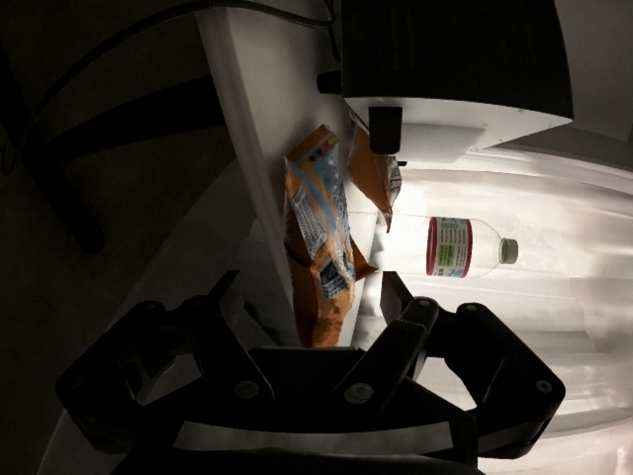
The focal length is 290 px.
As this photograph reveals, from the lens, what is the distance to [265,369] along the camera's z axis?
2.81 inches

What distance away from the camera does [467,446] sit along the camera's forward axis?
0.042 meters

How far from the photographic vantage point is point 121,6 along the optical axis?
21.41 inches

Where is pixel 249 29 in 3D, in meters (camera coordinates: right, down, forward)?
(-0.031, -0.098, 0.107)

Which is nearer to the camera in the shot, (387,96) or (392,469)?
(392,469)

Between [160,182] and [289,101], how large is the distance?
3.046ft

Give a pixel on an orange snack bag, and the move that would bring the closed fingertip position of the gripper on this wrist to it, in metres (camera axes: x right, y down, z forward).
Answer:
(367, 168), offset (0.056, -0.096, 0.132)

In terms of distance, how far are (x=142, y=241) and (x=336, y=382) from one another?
3.231 feet

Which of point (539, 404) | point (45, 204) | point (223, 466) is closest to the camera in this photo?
point (223, 466)

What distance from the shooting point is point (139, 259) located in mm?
840

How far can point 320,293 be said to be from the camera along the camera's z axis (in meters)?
0.138

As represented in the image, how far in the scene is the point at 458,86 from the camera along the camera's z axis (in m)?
0.159

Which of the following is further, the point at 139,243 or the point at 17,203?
the point at 139,243

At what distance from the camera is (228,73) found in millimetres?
109

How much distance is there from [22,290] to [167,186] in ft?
2.066

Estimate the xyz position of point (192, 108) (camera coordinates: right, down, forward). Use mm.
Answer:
(-121, -125, 240)

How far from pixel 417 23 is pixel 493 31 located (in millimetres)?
56

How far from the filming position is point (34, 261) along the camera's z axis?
468 mm

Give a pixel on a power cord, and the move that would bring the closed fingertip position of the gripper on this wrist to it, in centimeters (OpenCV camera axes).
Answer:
(175,12), offset (-4.9, -10.7, -8.4)
